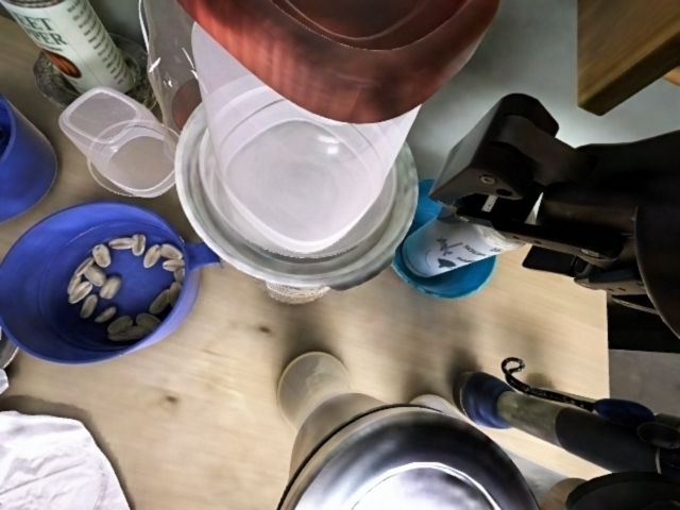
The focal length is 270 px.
Determine whether the little tub seen at [139, 155] is positioned at a distance of less than 30 centimeters from the camera.
a. Yes b. No
a. Yes

what is distance of the blue container seen at [44, 286] to the camera
a. 33.4 centimeters b. 19.0 centimeters
b. 19.0 centimeters

Find the depth of the spot at pixel [189, 140].
a. 3.1 centimeters b. 17.6 centimeters c. 5.6 centimeters d. 9.9 centimeters
d. 9.9 centimeters

how far apart the little tub seen at [139, 155] and the blue container seen at [44, 286]
a. 11.4 centimeters b. 4.3 centimeters c. 7.0 centimeters
a. 11.4 centimeters

What's the depth to the spot at pixel [549, 39]?
a. 83.3 centimeters b. 7.9 centimeters c. 17.3 centimeters d. 38.0 centimeters
c. 17.3 centimeters

Does the camera see the spot at pixel [138, 98] at a greater distance than the spot at pixel [97, 376]?
a. Yes b. No
a. Yes

What's the camera's distance to the spot at pixel [600, 258]?
a. 15.1 centimeters b. 23.5 centimeters c. 9.7 centimeters d. 6.2 centimeters
c. 9.7 centimeters

How far does the spot at pixel [33, 196] lie from the point of view of this shot?
a. 120.1 centimeters b. 67.1 centimeters c. 37.5 centimeters d. 21.0 centimeters
d. 21.0 centimeters

